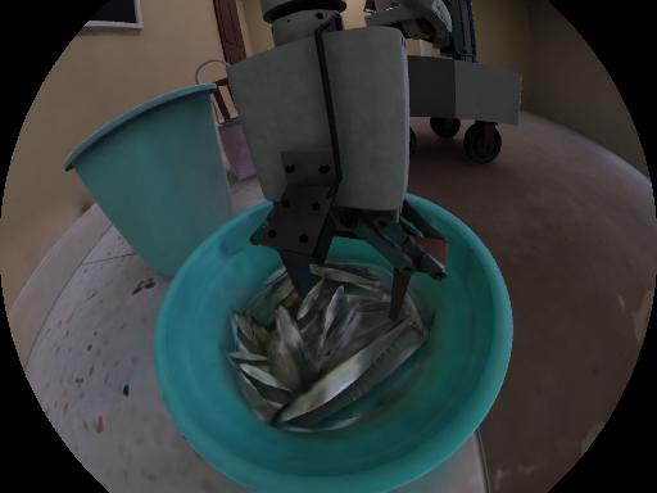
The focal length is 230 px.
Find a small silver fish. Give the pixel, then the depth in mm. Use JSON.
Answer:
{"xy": [302, 401], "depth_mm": 161}

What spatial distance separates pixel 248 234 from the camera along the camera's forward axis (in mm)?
274

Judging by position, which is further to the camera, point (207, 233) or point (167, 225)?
point (207, 233)

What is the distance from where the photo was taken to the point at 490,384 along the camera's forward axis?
88 mm

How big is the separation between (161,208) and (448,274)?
39.3 cm

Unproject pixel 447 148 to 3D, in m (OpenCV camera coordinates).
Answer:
(0.554, -0.459, 0.892)

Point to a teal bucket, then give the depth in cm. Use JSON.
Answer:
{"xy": [136, 161], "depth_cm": 21.8}

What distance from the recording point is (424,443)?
0.251 ft

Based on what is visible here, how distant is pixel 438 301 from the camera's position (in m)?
0.215

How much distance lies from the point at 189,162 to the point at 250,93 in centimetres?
27.4

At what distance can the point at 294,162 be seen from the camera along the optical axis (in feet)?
0.329

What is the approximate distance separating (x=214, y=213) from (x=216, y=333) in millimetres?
233

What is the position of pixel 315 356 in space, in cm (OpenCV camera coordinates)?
(-1.4, 11.1, 21.0)

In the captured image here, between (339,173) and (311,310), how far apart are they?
19.2 centimetres

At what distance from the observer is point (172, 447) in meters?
0.145

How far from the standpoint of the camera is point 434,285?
0.225 meters

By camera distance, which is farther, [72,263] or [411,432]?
[72,263]

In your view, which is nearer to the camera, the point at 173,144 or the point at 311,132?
the point at 311,132

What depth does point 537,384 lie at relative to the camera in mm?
188
